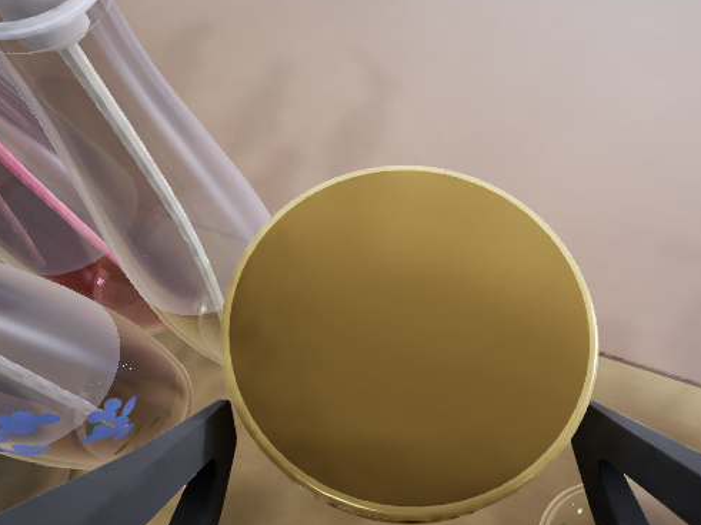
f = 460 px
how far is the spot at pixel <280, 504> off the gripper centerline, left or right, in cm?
left: 6.0 centimeters
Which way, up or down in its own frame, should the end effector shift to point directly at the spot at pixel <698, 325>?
down
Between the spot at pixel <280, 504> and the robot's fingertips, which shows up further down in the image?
the spot at pixel <280, 504>
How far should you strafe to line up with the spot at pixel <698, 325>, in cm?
right: 19.4 centimeters
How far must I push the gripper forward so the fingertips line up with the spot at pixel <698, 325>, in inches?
6.3 inches
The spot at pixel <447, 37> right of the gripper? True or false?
true
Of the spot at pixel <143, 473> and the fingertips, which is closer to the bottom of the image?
the spot at pixel <143, 473>
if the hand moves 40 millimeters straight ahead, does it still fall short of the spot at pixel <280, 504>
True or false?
true
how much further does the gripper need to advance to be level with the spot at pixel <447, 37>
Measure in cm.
36.3 centimeters
